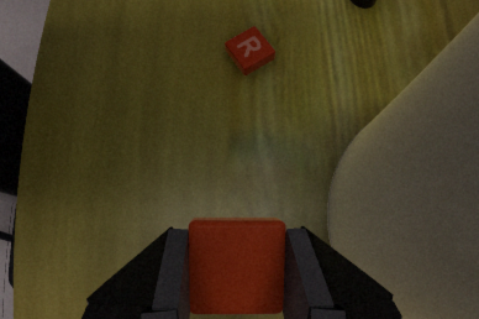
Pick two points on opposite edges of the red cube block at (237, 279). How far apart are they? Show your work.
True size ≈ 3.1 cm
Edge pixels: (237, 217), (237, 314)
Size in the image = 314 - 217 = 97 px
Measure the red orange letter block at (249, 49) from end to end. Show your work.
True size ≈ 3.2 cm
Edge pixels: (232, 60), (266, 40)
Size in the image = sqrt((266 - 232)^2 + (60 - 40)^2) = 39 px
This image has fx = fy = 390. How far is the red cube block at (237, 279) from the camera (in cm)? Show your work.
Depth = focal length * true size / size in the image = 390 * 3.1 / 97 = 12.5 cm
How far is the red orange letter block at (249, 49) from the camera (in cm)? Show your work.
Depth = focal length * true size / size in the image = 390 * 3.2 / 39 = 32.0 cm
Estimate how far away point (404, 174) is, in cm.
14.4
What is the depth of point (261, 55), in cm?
29.8
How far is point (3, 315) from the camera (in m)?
1.041
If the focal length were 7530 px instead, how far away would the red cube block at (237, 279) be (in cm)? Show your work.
Depth = focal length * true size / size in the image = 7530 * 3.1 / 97 = 240.6 cm
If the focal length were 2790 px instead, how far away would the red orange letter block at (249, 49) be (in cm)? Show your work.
Depth = focal length * true size / size in the image = 2790 * 3.2 / 39 = 228.9 cm
